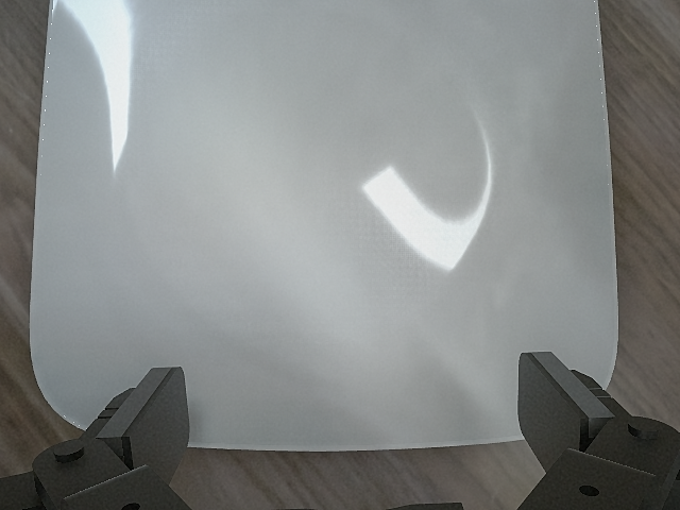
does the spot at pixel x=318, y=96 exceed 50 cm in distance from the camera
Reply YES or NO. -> NO
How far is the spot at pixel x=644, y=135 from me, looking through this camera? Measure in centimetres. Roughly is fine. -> About 23 cm
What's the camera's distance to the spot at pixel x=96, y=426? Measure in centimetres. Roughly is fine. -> About 12 cm
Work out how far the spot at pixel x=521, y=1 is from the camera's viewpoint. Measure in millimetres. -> About 220 mm
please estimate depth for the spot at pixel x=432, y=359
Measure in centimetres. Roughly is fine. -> About 21 cm
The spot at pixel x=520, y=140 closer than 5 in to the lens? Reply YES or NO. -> NO
